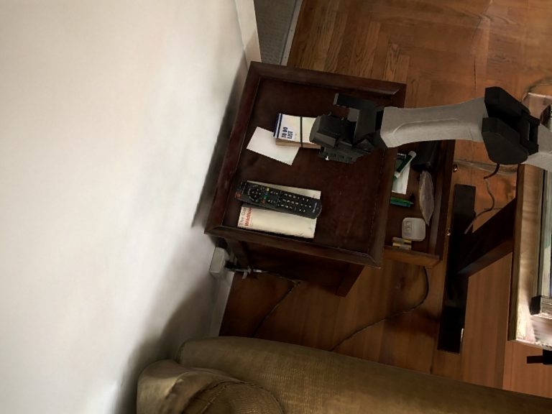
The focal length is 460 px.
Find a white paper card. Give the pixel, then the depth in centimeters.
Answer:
(259,144), 121.1 centimeters

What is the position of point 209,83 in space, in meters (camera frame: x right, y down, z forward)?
(-0.153, -0.285, 1.057)

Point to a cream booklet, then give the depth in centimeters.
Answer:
(271,221), 113.4 centimeters

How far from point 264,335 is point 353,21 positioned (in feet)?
4.790

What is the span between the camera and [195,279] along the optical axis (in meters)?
1.267

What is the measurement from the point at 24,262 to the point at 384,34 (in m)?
1.955

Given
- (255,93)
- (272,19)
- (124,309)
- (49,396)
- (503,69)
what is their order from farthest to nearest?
(272,19), (503,69), (255,93), (124,309), (49,396)

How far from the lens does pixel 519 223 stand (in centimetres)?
106.2

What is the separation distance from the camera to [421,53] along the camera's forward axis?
2.056m

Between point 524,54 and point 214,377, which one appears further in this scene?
point 524,54

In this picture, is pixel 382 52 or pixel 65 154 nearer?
pixel 65 154

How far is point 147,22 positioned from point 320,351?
765mm

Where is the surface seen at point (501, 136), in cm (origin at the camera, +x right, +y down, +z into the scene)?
(37.4, -11.6, 76.3)

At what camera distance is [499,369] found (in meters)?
1.616

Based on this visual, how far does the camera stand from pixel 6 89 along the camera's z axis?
445 mm

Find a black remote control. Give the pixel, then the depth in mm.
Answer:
(256, 197), 1110 mm

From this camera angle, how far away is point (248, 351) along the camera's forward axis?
40.22 inches

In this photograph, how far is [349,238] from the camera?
1116mm

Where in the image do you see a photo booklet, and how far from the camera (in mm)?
(403, 179), 1273 mm

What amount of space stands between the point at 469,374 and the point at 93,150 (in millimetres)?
1512

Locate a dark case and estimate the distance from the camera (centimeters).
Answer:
[429, 150], 125.9 centimeters

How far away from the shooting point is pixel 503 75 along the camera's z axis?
1.998m
